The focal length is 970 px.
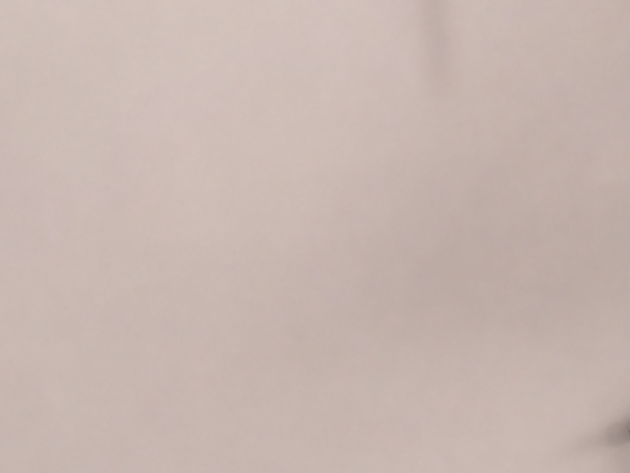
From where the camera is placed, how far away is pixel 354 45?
13.3 centimetres

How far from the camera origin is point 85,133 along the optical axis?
0.131m

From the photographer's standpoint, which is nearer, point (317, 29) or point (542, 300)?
point (317, 29)

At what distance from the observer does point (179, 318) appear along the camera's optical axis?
14.4cm

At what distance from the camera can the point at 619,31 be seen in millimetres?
138

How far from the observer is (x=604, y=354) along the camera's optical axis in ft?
0.517

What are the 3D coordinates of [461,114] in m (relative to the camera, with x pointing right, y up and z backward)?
(0.020, 0.017, -0.139)

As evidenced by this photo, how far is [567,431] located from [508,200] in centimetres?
4.3

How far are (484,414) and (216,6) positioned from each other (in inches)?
3.03

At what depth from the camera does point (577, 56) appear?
0.455 ft

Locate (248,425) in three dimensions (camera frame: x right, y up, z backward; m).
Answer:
(-0.010, -0.030, -0.153)

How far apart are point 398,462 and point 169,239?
5.5 cm

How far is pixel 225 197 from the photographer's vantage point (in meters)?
0.138

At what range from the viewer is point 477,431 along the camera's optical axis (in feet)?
0.524

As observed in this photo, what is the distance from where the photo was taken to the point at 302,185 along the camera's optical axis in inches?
5.48

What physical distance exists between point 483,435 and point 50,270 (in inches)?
2.93

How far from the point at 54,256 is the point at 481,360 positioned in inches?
2.66

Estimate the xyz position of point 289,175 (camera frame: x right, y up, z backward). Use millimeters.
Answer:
(-4, 8, -138)
